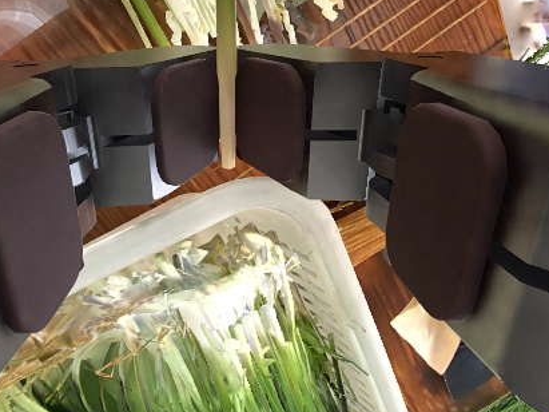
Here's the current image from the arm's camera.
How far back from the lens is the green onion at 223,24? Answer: 11.4 centimetres
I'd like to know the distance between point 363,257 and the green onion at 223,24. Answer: 27.4 centimetres
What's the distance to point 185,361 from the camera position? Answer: 22.2 centimetres
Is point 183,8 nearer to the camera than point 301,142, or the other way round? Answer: point 301,142
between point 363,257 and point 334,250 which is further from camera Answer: point 363,257
